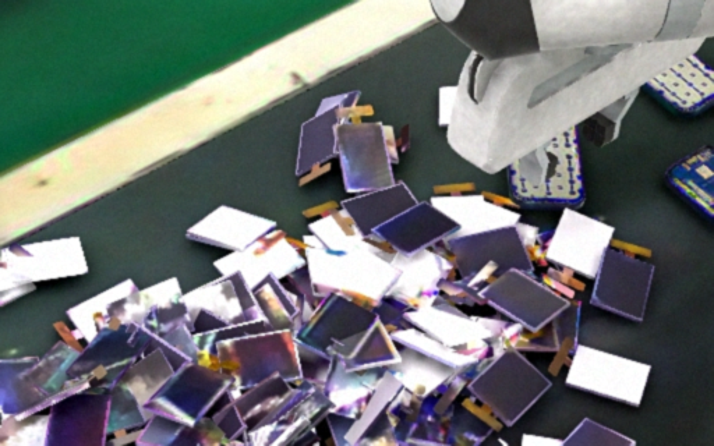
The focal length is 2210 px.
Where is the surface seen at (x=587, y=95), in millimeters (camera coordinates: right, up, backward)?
(137, 76, -1310)

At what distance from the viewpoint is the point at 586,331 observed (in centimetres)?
135.7

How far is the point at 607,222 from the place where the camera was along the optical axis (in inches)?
55.87

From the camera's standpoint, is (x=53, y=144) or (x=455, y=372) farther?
(x=53, y=144)

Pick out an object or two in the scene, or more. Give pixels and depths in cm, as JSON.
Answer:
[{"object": "loose screen", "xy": [533, 300], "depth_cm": 133.8}]

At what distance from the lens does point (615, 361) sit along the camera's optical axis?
133.8 centimetres

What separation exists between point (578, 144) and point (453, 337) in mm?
210

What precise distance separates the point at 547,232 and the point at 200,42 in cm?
28.1

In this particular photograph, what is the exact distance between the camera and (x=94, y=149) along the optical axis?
1424 millimetres

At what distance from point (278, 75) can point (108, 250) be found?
0.191 m

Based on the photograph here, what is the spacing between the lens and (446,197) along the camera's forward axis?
4.628 feet

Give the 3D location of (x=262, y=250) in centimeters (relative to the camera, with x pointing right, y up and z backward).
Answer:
(-5.8, -1.7, -134.7)

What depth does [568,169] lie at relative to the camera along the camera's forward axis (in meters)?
1.435

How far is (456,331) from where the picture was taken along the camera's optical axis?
1.313 metres

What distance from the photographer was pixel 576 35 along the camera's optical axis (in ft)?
3.711

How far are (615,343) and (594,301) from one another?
0.029m

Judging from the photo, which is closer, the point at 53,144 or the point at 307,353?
the point at 307,353
